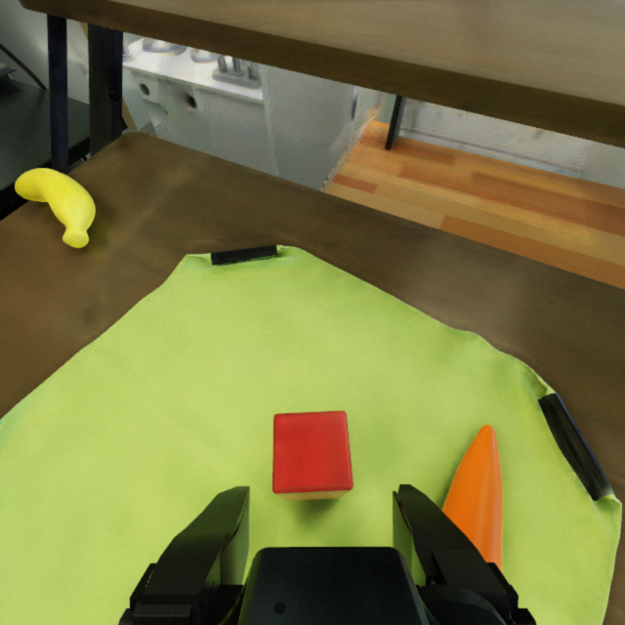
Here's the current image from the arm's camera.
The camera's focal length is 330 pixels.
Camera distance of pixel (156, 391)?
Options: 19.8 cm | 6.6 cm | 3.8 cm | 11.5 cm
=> 19.8 cm
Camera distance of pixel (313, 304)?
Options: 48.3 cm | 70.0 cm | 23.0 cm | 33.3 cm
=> 23.0 cm
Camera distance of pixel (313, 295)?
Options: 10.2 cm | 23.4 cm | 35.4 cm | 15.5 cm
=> 23.4 cm
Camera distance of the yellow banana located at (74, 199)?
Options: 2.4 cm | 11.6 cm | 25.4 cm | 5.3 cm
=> 25.4 cm
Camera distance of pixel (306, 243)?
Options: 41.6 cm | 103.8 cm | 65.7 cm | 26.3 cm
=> 26.3 cm
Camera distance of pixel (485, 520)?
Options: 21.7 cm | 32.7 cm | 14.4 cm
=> 14.4 cm
